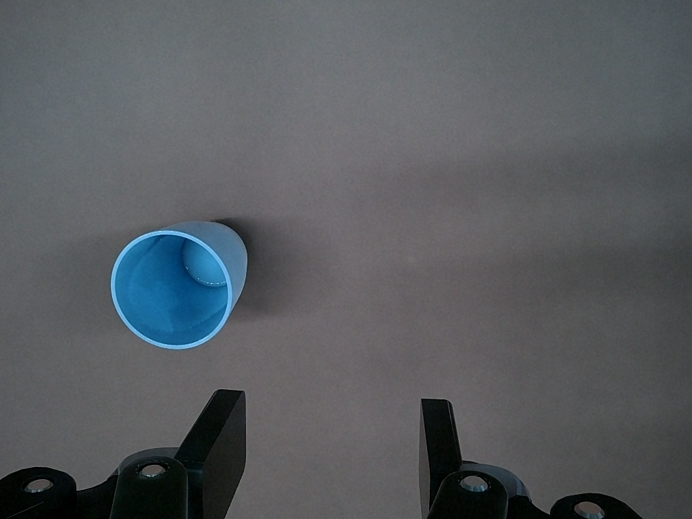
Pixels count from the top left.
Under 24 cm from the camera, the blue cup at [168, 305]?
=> No
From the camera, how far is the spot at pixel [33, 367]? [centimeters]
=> 54.7 cm
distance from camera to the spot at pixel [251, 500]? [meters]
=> 0.562 m
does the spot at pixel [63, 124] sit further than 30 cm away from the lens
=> Yes
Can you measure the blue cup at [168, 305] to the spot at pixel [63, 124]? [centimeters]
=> 16.6 cm
